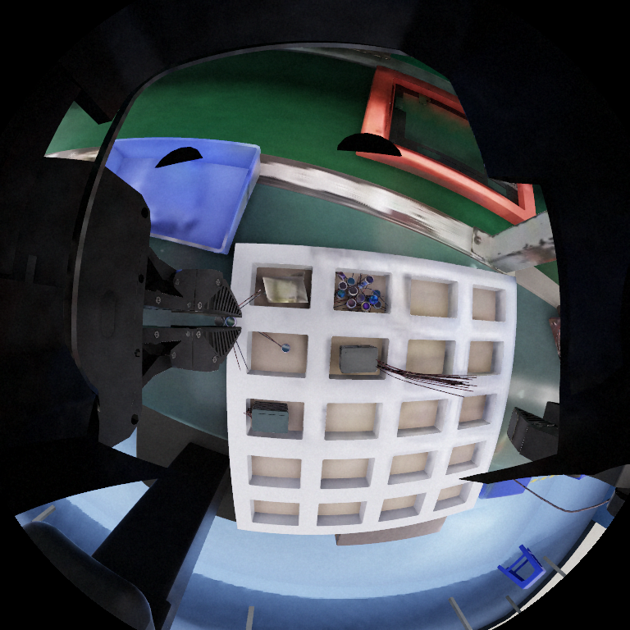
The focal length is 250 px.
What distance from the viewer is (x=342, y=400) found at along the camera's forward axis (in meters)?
0.238

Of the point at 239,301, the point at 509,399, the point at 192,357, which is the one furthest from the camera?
the point at 509,399

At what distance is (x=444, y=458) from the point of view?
0.244 m

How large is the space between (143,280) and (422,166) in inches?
12.62

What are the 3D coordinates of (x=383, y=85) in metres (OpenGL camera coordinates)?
(0.103, 0.346, -0.253)

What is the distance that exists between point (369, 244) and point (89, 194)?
0.892 feet

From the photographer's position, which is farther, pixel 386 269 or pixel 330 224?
pixel 330 224

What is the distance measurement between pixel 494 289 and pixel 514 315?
0.152 feet

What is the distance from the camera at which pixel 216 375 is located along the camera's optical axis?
0.255m

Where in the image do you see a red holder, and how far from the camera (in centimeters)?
[466,185], 25.8 centimeters

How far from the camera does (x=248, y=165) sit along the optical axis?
0.249 metres

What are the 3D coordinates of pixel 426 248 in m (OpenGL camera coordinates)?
(0.133, 0.080, -0.271)

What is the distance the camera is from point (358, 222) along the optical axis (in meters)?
0.267

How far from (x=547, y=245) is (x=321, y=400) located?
291mm

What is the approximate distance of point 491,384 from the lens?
249 millimetres

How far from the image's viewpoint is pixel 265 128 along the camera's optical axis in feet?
0.885

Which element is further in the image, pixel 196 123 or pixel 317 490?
pixel 196 123

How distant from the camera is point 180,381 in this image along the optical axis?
252mm
